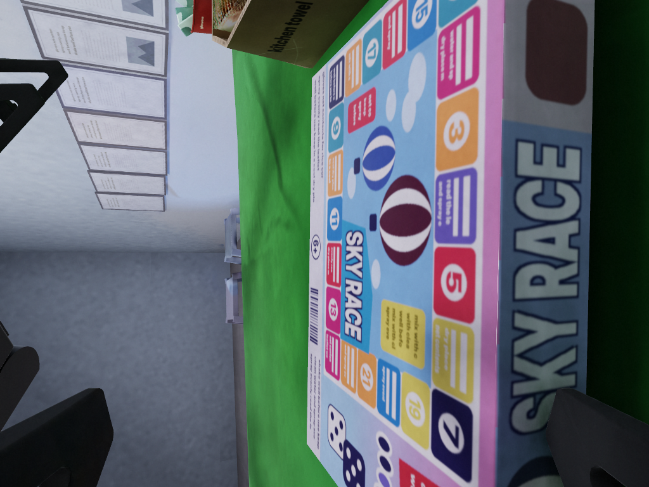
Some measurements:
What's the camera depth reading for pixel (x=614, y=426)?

2.8 inches

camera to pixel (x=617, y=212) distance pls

4.5 inches

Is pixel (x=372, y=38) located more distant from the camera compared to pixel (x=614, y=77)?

yep

